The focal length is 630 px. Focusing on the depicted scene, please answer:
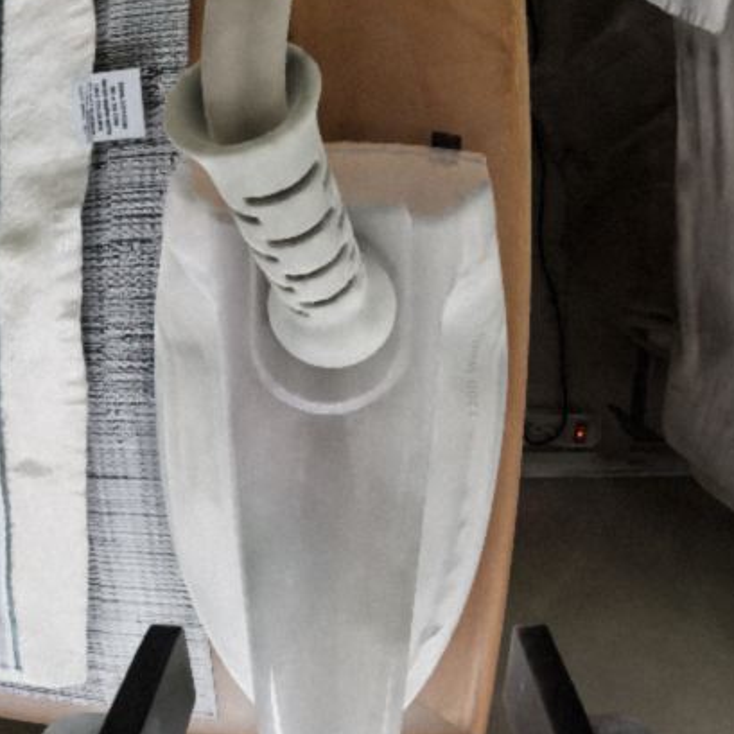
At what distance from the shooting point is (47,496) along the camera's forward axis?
22.5 centimetres

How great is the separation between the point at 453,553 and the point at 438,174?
12.5cm

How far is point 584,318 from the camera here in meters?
0.85

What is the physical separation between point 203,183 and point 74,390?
0.429ft

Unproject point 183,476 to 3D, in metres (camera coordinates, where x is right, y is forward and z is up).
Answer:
(-0.058, 0.189, -0.034)

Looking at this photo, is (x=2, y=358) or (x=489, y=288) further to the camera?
(x=2, y=358)

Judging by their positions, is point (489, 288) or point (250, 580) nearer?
point (250, 580)

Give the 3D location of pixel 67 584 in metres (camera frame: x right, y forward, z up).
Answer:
(-0.127, 0.233, -0.089)

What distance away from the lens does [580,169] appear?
759 mm

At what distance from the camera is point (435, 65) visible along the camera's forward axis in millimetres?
199

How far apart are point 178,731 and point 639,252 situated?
2.074 feet

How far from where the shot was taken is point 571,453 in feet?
2.92

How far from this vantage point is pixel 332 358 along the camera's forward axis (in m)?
0.09

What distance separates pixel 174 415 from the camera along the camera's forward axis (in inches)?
7.35

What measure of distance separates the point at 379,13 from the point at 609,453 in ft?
2.70

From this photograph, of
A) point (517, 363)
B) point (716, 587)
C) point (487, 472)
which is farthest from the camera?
point (716, 587)

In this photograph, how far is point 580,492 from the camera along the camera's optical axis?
0.77m
